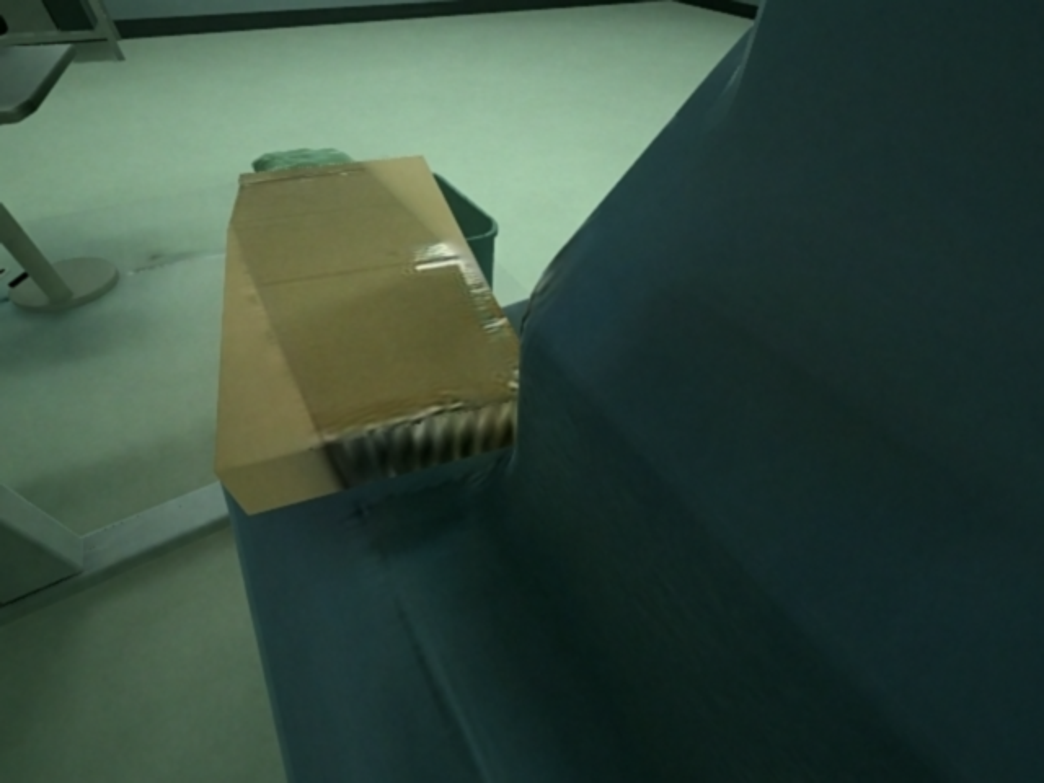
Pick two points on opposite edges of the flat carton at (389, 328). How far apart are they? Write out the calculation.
True size ≈ 19.0 cm
Edge pixels: (220, 346), (505, 317)
Size in pixels = √((505 − 220)² + (346 − 317)²) = 286 px
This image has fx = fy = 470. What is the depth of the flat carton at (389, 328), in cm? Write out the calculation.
Distance from the camera = focal length × true size / size in pixels = 470 × 19.0 / 286 = 31.2 cm
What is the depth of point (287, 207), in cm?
44.9
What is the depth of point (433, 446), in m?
0.283
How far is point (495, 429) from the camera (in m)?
0.292
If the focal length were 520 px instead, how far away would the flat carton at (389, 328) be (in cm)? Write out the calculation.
Distance from the camera = focal length × true size / size in pixels = 520 × 19.0 / 286 = 34.5 cm
